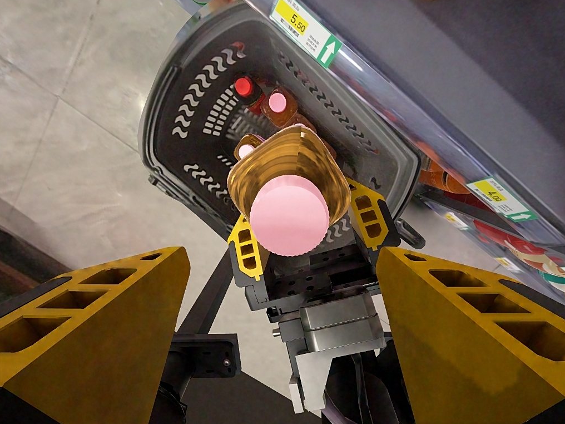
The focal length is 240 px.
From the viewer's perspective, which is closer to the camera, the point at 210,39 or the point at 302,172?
the point at 302,172

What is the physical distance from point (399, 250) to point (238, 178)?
0.348ft

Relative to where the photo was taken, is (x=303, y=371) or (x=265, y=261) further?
(x=265, y=261)

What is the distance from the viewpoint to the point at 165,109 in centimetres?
44.5

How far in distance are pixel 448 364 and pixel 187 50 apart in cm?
51.2

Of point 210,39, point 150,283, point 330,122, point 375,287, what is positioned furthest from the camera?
point 330,122

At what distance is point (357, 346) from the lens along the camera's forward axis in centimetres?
13.3

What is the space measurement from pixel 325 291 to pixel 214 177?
1.563ft

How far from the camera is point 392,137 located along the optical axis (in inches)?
16.68

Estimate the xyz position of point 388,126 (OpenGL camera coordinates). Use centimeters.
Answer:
(18.3, 14.8, -41.4)

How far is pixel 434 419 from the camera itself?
6.5cm

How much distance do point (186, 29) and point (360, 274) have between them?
45.7 cm

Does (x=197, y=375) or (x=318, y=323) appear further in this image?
(x=197, y=375)

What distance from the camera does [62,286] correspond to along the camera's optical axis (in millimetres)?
65

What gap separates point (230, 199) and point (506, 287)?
54.0cm

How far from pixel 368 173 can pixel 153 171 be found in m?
0.475

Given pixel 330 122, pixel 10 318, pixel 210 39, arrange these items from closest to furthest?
pixel 10 318
pixel 210 39
pixel 330 122

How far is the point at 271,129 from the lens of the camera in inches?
29.76

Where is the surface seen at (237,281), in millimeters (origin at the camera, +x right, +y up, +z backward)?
(-38, -58, -200)

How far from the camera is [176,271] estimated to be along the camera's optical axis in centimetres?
9.0

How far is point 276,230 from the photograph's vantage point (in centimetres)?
11.6

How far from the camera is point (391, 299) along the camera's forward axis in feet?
0.286

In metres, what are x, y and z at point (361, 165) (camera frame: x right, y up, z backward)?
(0.210, 0.122, -0.633)
